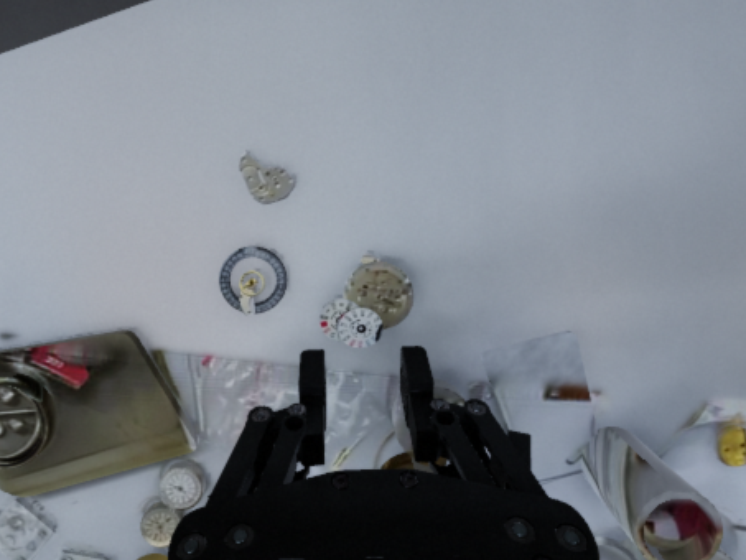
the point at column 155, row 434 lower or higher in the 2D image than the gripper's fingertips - Lower.
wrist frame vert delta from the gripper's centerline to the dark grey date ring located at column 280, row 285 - Up 1.4 cm.
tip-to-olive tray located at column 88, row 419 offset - Left 10.3 cm, down 3.3 cm, forward 1.4 cm.
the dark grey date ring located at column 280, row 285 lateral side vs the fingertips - Left.
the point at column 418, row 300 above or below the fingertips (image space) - Above.
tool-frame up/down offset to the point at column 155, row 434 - Down 3.9 cm.
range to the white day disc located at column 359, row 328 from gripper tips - 2.5 cm.
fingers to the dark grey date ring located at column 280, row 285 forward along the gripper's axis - 3.4 cm.
